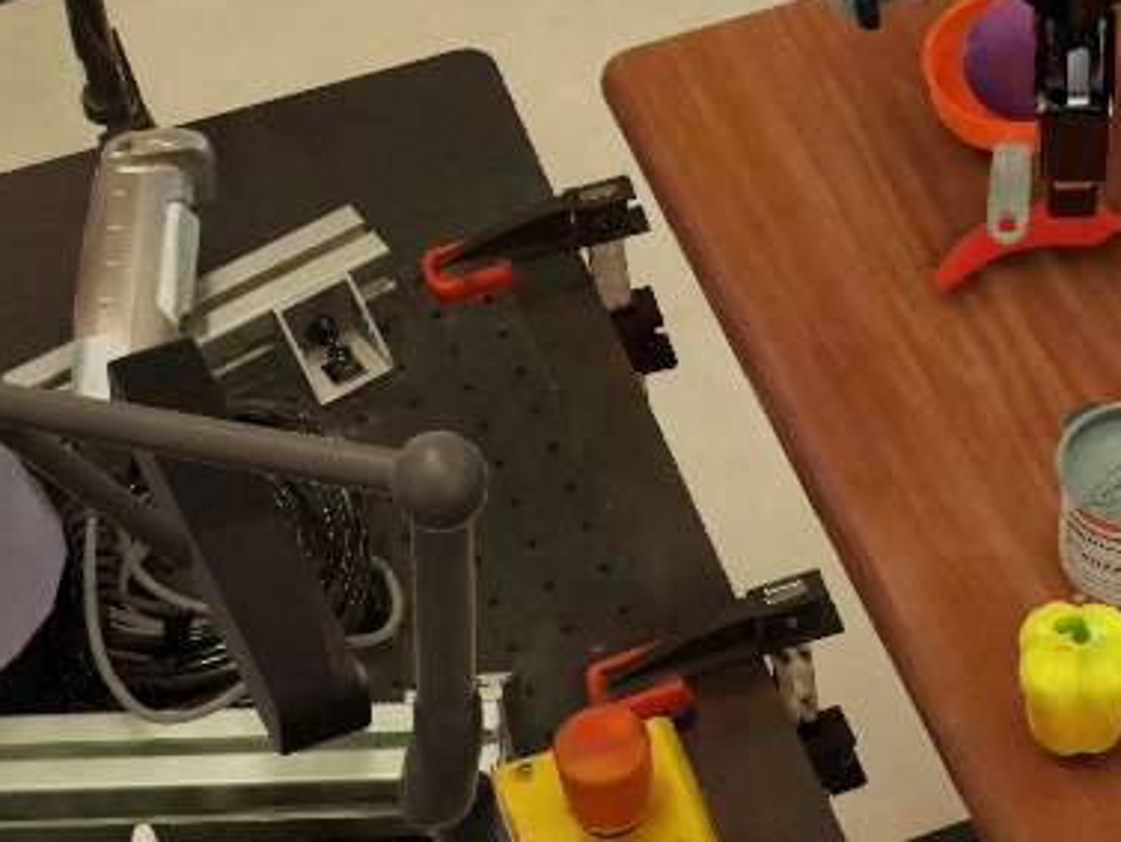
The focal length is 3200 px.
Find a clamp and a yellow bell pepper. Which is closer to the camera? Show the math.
Clamp: at (605, 230), depth ≈ 152.3 cm
Yellow bell pepper: at (1068, 691), depth ≈ 121.9 cm
Compare the depths: 121.9 < 152.3
Answer: yellow bell pepper
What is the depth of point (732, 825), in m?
1.30
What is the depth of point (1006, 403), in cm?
139.9
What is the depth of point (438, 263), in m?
1.51
